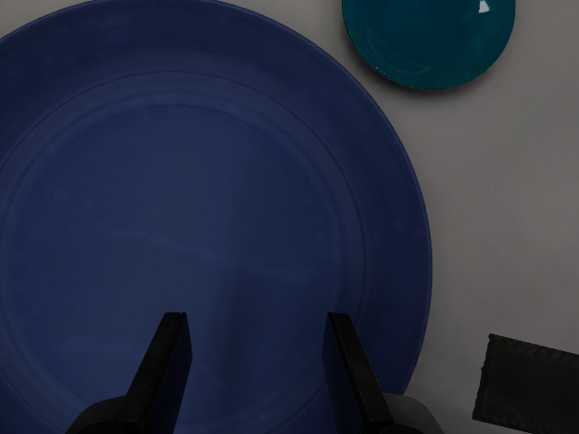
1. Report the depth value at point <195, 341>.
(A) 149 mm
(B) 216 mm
(A)
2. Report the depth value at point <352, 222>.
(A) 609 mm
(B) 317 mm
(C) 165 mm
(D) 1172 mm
(C)
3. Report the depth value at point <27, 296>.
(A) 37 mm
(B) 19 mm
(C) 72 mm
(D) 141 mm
(D)
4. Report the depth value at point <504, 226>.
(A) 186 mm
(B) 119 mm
(A)
